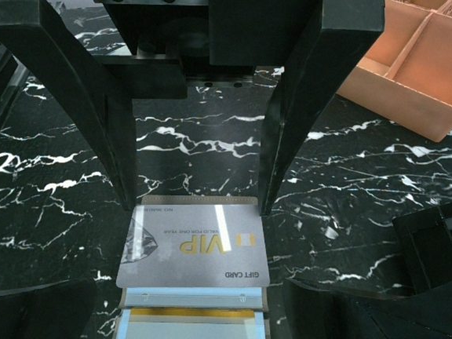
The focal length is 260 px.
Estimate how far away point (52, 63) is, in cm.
10.4
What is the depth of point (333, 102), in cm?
32.1
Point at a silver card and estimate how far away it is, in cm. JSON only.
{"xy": [231, 239], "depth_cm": 16.1}
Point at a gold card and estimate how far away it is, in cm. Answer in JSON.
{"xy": [152, 312], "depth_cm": 17.8}
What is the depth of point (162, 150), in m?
0.28
